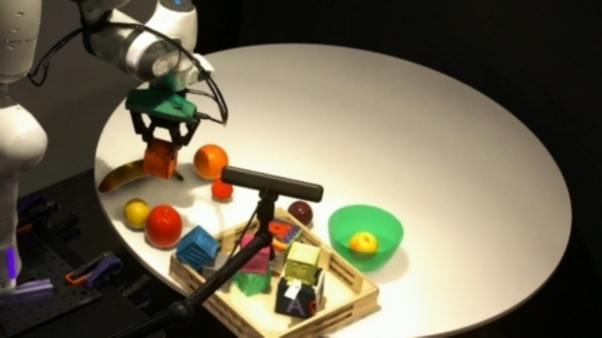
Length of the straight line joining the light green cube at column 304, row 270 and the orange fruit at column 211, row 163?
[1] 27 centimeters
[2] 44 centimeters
[2]
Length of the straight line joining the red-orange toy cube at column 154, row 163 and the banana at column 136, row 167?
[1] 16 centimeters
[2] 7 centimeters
[1]
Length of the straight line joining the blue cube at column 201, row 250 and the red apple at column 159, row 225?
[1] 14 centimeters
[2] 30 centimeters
[1]
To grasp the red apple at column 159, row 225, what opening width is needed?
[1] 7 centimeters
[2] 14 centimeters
[1]
